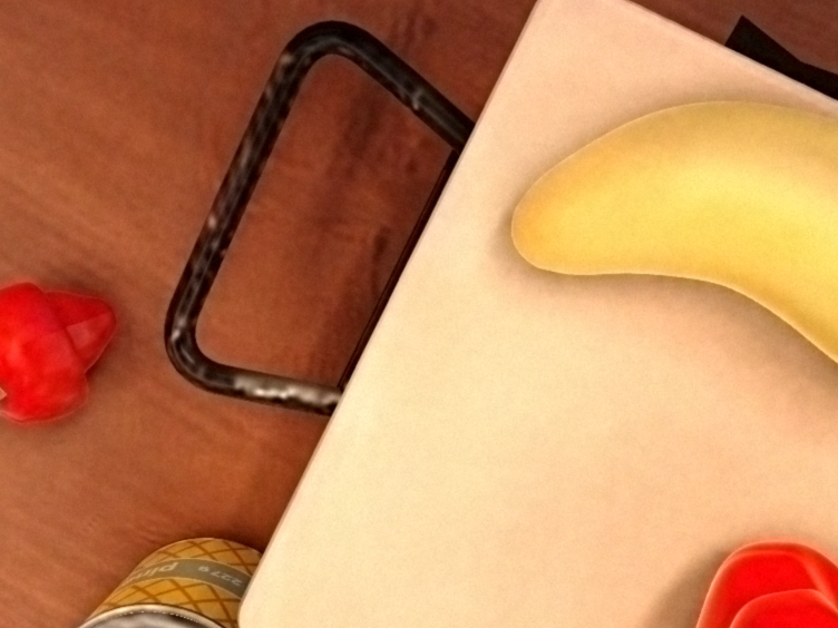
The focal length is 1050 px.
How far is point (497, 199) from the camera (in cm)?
20.0
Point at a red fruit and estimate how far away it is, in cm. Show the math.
Location: (49, 352)
Edges: (13, 421), (43, 291)
Apparent size = sqrt((43 - 13)^2 + (421 - 291)^2) = 133 px
True size ≈ 3.7 cm
Distance from the camera = focal length * true size / apparent size = 1050 * 3.7 / 133 = 29.2 cm
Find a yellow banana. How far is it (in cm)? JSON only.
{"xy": [806, 257], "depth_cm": 16.8}
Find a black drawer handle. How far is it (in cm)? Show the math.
Location: (253, 150)
Edges: (226, 396), (395, 53)
Apparent size = sqrt((395 - 226)^2 + (396 - 53)^2) = 382 px
True size ≈ 9.5 cm
Distance from the camera = focal length * true size / apparent size = 1050 * 9.5 / 382 = 26.1 cm
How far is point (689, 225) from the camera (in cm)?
17.1
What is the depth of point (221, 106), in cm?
30.4
